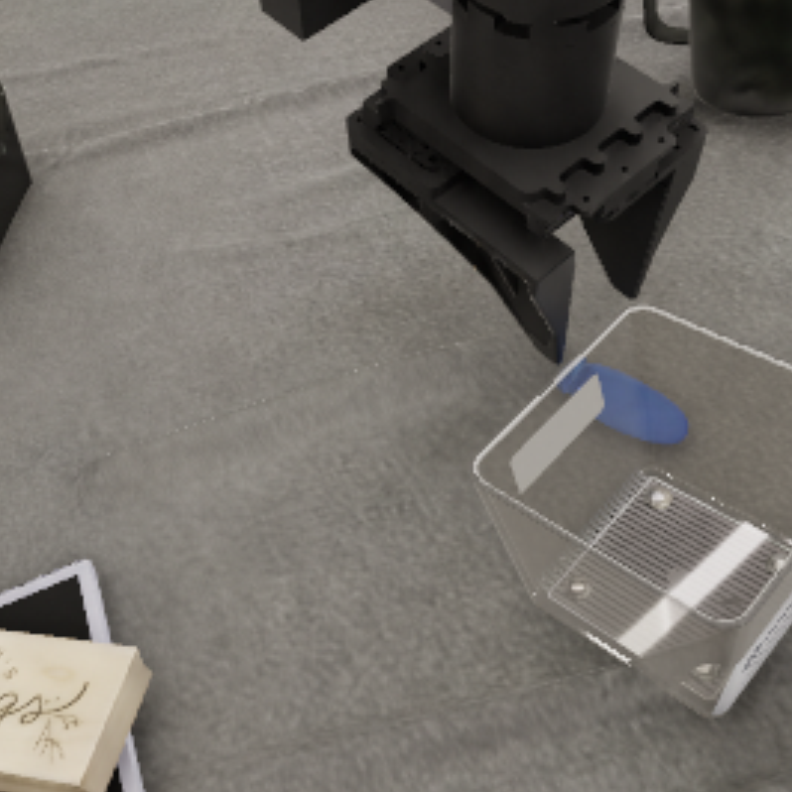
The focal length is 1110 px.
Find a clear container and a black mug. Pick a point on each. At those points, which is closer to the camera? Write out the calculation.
Clear container: at (644, 596), depth ≈ 32.7 cm
Black mug: at (751, 28), depth ≈ 56.8 cm
Comparison: 32.7 < 56.8
Closer to the camera: clear container
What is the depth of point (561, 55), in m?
0.353
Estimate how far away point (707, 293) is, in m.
0.520
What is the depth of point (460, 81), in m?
0.384
